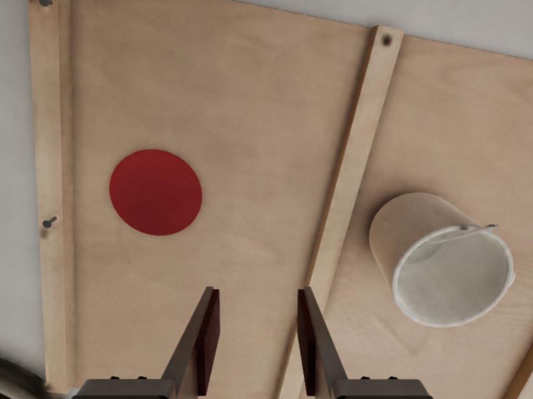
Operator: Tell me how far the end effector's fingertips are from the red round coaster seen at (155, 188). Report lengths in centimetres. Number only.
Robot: 19.4
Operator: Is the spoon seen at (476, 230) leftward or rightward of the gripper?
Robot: right
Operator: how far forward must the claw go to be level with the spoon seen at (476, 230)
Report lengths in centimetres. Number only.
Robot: 5.8
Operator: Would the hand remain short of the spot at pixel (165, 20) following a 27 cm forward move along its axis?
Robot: no
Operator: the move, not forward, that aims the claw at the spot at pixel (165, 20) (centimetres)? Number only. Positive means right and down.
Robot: (-7.9, -17.8)
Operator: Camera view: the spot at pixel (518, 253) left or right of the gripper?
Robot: right
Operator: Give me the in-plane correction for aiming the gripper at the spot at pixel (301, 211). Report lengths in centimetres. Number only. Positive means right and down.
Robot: (3.9, -0.9)
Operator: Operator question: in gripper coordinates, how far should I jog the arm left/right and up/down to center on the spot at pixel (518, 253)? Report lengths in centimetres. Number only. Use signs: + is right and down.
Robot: (26.1, 3.7)
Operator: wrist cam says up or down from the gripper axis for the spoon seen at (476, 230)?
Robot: up
